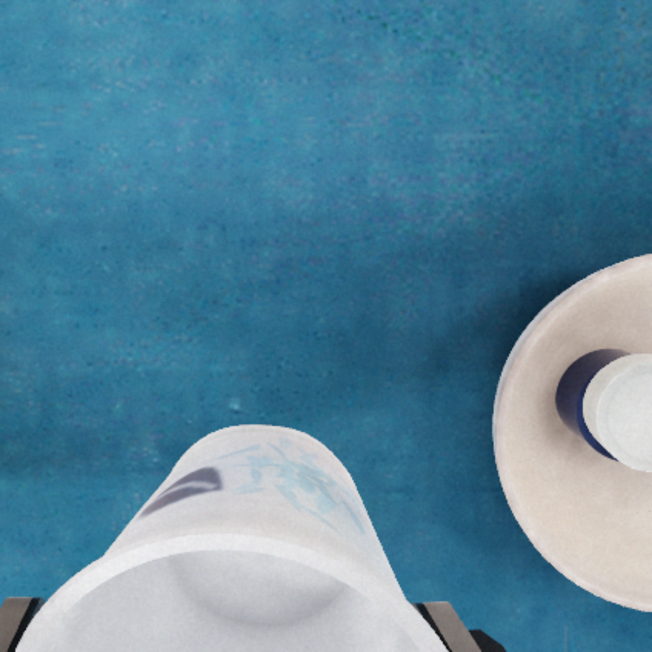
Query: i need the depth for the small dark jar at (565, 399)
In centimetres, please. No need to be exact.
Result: around 29 centimetres
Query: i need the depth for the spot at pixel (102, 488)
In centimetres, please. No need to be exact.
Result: around 30 centimetres
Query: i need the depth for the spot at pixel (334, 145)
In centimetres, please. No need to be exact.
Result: around 28 centimetres
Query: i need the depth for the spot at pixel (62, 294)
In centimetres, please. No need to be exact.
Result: around 28 centimetres
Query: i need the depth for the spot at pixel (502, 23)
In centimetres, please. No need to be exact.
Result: around 28 centimetres
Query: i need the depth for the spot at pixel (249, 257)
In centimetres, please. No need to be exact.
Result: around 28 centimetres
